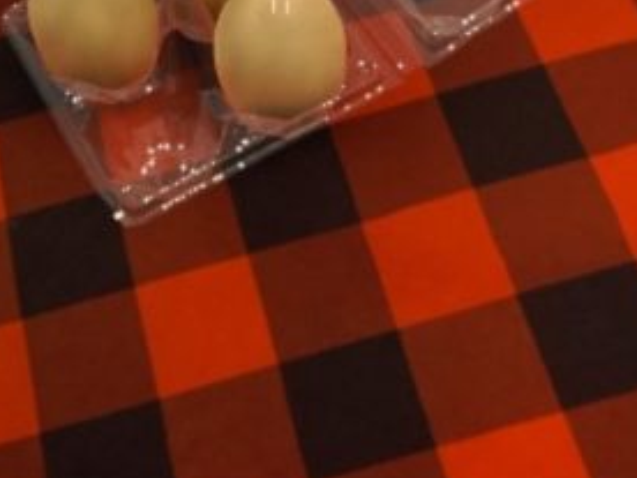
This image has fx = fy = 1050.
Tell me the distance from the viewpoint to the spot at pixel x=476, y=252.
around 35.7 centimetres
Using depth, how far is the spot at pixel x=358, y=116 from the spot at pixel x=5, y=400?
around 15.9 centimetres
Based on this photo, what's the distance between the spot at pixel x=520, y=255 and the spot at pixel x=183, y=236?
around 11.4 centimetres
